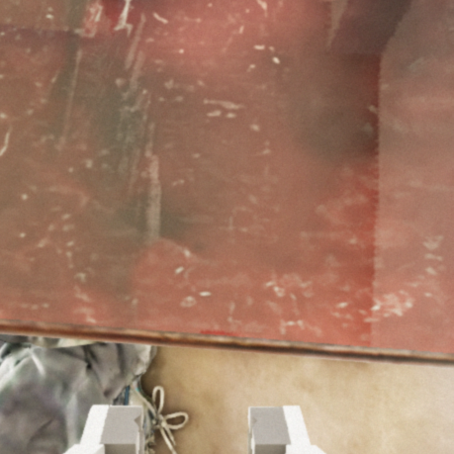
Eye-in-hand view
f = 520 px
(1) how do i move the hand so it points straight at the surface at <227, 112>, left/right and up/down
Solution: 1.1 centimeters right and 8.2 centimeters up.
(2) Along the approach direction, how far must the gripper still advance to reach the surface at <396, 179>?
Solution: 5.2 centimeters.
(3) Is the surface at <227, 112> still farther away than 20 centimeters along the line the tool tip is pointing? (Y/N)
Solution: N.
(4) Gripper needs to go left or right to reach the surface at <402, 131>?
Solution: Right.
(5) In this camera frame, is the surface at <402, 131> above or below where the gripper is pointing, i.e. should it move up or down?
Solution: Up.
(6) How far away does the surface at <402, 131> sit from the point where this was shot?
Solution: 18.6 centimeters.
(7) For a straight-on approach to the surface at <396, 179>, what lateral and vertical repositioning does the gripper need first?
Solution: 7.0 centimeters right and 6.0 centimeters up.
